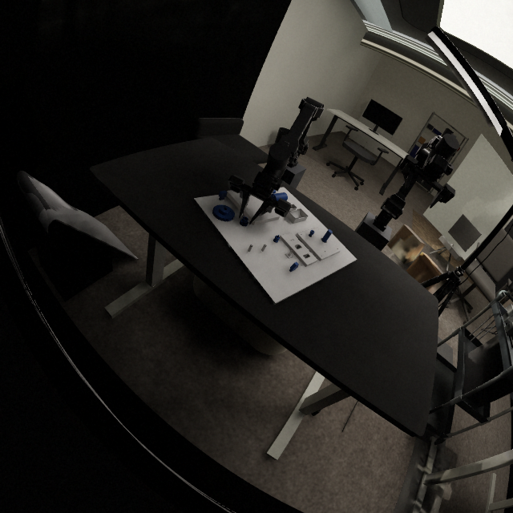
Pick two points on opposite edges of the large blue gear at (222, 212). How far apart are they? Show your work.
Physical span ≈ 6.0 cm
Edges: (213, 209), (233, 216)
Span in the image = √((233 - 213)² + (216 - 209)²) = 21 px
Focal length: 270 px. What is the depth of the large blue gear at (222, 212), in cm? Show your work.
Distance = focal length · physical span / span in the image = 270 · 6.0 / 21 = 77.1 cm
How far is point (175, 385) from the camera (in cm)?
106.4
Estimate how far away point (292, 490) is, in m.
0.867
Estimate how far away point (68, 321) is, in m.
1.029
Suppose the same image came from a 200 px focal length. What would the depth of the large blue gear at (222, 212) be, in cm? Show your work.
Distance = focal length · physical span / span in the image = 200 · 6.0 / 21 = 57.1 cm
